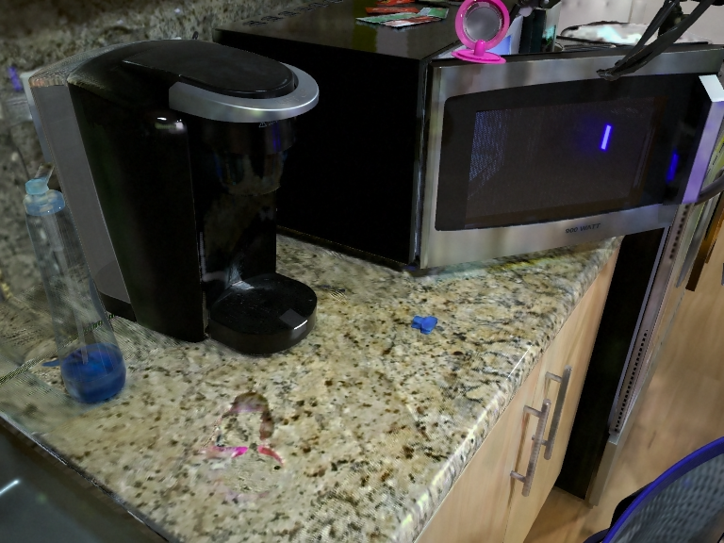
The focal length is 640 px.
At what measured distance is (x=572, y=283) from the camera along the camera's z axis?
86.2cm

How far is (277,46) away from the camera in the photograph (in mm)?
795

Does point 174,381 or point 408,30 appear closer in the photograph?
point 174,381

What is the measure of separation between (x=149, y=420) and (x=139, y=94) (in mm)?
321

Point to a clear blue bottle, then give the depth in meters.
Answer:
(83, 355), 0.631 meters

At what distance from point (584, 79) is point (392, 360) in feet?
1.31

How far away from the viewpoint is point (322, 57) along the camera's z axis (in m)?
0.77

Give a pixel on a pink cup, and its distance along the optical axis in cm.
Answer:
(489, 20), 66.0 cm

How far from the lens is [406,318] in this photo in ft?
2.60

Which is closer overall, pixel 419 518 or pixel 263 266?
pixel 419 518

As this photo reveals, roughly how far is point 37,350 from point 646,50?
2.291 feet

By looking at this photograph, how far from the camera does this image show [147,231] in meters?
0.67

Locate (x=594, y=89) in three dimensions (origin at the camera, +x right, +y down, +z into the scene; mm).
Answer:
(277, -218, 760)

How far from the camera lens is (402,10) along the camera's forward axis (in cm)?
93.8

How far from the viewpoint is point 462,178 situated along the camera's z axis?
0.78 m

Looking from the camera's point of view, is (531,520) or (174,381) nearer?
(174,381)

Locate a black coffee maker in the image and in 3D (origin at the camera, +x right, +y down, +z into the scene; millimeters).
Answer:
[231,132], at (-122, -130, 596)

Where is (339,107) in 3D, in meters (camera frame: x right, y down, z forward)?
(-0.028, -0.203, 0.790)

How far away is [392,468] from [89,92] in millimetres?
454

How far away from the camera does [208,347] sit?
29.20 inches
